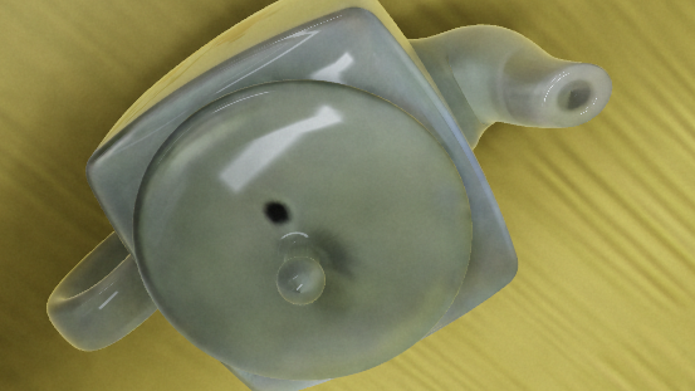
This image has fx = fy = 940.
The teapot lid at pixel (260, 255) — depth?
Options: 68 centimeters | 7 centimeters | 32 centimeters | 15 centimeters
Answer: 15 centimeters
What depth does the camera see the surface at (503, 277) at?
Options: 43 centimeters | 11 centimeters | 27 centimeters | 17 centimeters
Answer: 17 centimeters
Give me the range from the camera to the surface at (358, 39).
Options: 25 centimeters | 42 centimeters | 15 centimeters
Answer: 15 centimeters
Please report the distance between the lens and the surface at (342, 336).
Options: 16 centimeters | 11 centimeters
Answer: 16 centimeters
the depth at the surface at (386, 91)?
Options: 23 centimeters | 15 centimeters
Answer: 15 centimeters
